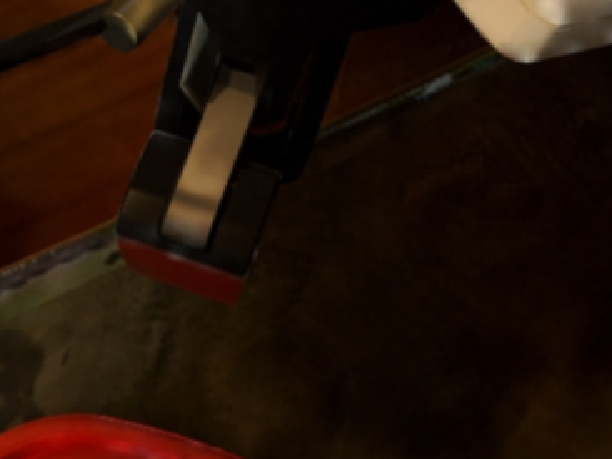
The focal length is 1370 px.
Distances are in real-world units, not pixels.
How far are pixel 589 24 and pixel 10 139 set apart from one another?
1.34 m

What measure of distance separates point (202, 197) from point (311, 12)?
0.135 ft

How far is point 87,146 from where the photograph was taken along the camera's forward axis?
1463 mm

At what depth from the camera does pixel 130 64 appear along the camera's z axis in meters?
1.50

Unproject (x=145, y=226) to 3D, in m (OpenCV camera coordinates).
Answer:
(-0.030, -0.001, 0.257)

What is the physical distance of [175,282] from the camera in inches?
11.87

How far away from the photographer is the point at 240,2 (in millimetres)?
244

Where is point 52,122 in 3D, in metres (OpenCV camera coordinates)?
(-0.271, -0.114, 1.470)

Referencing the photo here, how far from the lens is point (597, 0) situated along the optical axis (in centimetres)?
16.6

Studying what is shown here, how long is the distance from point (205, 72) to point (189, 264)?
3.7 centimetres

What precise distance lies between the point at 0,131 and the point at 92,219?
142mm

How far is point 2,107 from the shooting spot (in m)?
1.47

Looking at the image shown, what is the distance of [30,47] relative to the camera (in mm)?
179

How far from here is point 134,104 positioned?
4.866 feet

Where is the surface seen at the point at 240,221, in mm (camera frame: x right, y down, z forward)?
(-12, -2, 259)

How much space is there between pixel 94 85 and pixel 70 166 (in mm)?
96

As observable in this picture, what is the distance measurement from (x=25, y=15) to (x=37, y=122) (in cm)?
12.9

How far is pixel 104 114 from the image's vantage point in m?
1.48
